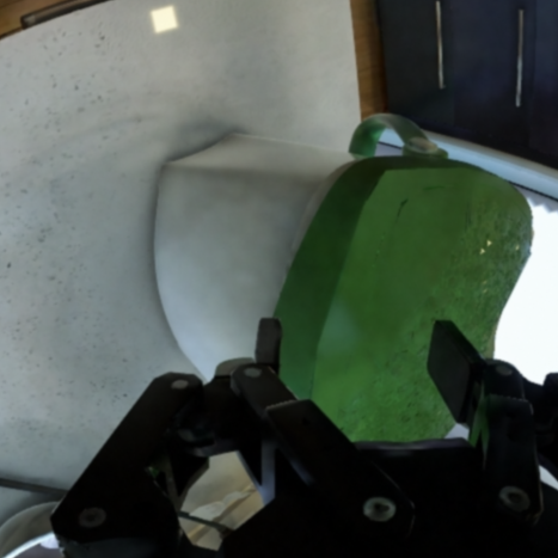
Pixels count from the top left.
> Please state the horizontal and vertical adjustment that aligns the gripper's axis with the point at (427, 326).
47 millimeters to the right, 20 millimeters down.
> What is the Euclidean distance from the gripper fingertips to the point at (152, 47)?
263 millimeters.
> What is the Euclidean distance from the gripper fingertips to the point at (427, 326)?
72 millimeters.
